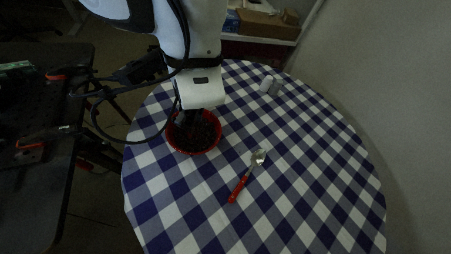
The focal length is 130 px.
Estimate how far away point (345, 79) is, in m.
0.748
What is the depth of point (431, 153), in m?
0.499
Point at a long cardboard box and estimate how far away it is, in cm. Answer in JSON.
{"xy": [265, 23], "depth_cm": 87.8}
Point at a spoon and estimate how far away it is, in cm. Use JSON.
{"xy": [255, 161], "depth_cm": 43.9}
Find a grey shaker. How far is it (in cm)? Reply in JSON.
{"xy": [273, 92], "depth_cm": 61.4}
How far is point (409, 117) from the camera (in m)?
0.541
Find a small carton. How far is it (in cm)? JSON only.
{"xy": [289, 19], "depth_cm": 93.1}
